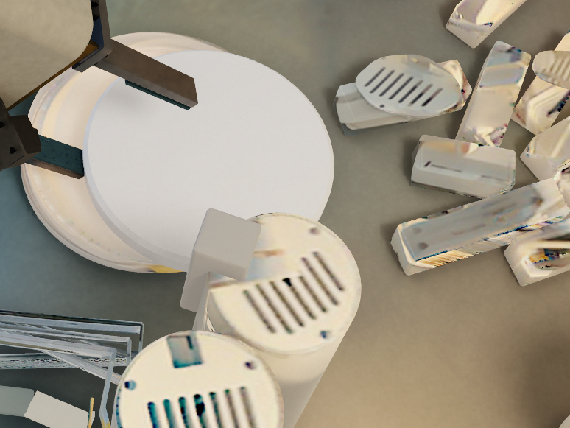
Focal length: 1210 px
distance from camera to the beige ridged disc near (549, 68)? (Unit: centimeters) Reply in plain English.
Around 91.9 cm.
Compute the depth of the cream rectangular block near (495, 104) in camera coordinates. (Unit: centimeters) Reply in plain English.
Depth: 89.9 cm.
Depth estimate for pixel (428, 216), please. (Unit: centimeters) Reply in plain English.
About 84.5 cm from the camera.
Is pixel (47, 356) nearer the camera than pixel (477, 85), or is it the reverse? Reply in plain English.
Closer: pixel (47, 356)
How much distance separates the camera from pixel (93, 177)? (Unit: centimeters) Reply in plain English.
Around 79.9 cm.
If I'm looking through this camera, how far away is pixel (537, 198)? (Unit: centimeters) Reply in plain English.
I'd say 86.7 cm.
